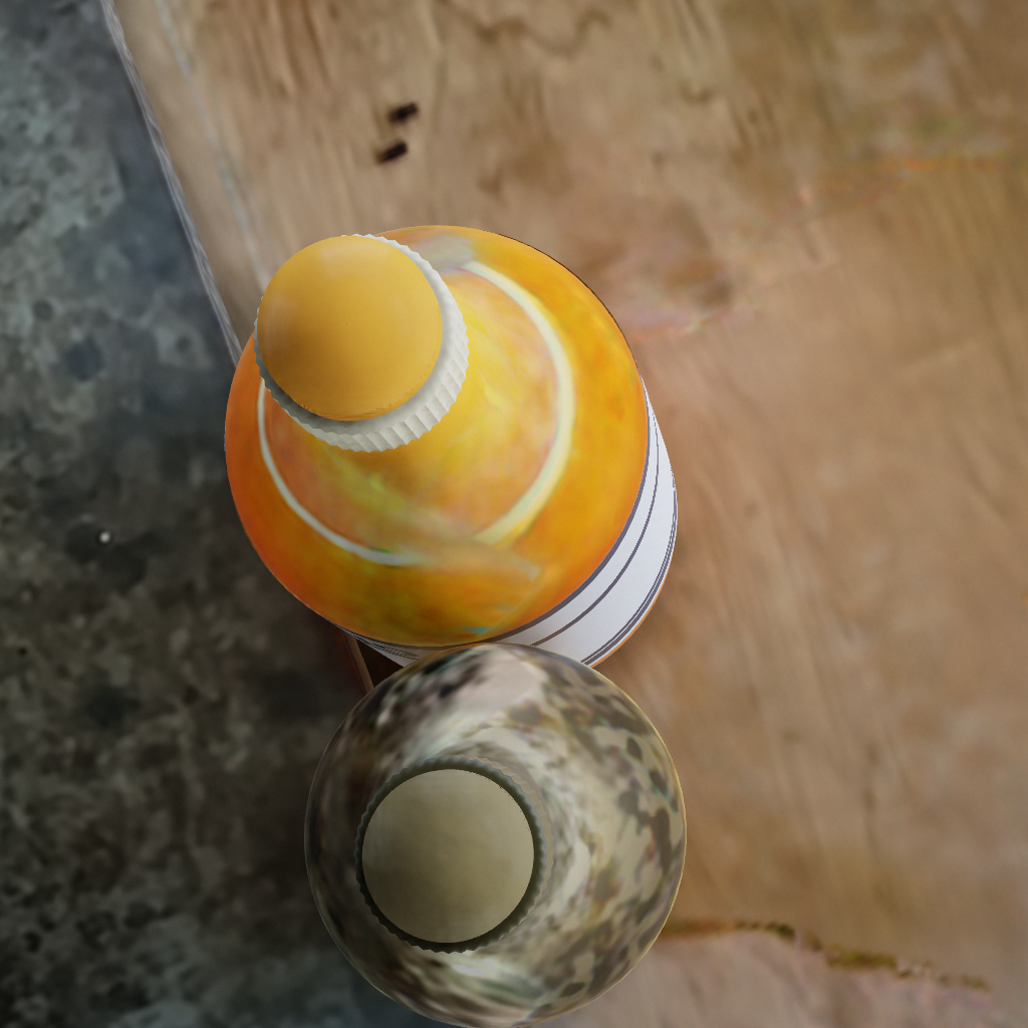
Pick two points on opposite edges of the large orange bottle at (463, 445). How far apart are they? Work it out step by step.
Actual span ~ 7.6 cm
Endpoints: (224, 443), (665, 448)
Apparent span = sqrt((665 - 224)**2 + (448 - 443)**2) = 441 px
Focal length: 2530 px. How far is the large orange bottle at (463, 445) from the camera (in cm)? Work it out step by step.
Distance from the camera = focal length * actual span / apparent span = 2530 * 7.6 / 441 = 43.6 cm
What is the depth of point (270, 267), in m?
0.549
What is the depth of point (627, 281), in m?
0.539
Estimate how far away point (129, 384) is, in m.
0.533
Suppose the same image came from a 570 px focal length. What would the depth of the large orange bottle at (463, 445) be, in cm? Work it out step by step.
Distance from the camera = focal length * actual span / apparent span = 570 * 7.6 / 441 = 9.8 cm
